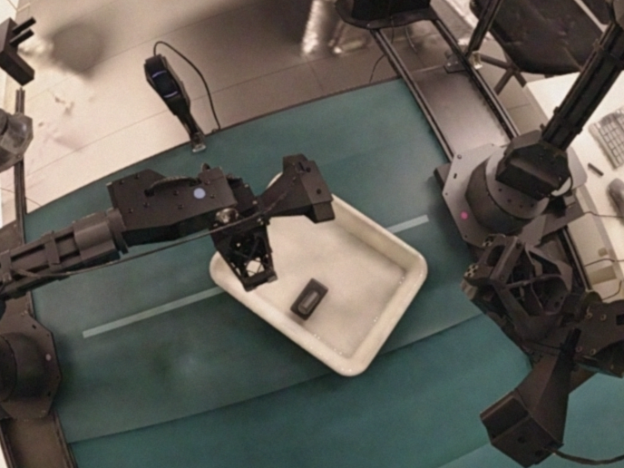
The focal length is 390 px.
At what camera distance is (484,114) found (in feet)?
2.383

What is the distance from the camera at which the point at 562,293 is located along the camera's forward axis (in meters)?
0.255

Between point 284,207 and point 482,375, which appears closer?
point 284,207

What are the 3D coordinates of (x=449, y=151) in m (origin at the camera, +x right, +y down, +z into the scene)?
(0.259, -0.156, 0.689)

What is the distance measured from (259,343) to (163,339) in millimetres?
166

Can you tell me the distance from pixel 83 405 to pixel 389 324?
55.6 cm

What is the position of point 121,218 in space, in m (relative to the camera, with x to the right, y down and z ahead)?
(-0.171, -0.016, 0.321)

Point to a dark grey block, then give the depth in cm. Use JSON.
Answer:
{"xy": [315, 290], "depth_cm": 60.4}

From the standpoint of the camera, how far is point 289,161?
1.468 ft

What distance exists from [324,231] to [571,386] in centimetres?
55.7

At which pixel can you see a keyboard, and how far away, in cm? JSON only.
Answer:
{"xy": [615, 132], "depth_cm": 72.7}

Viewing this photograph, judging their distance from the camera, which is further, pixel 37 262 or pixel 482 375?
pixel 482 375

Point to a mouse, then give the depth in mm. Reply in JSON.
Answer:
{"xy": [617, 189], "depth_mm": 683}

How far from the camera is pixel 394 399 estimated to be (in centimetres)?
58.1

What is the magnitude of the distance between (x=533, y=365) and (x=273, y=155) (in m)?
0.599

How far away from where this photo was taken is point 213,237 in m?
0.476

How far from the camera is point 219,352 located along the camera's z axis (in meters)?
0.600

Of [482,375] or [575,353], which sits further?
[482,375]

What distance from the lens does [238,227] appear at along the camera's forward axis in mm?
398

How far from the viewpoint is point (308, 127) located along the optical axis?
70.8 cm
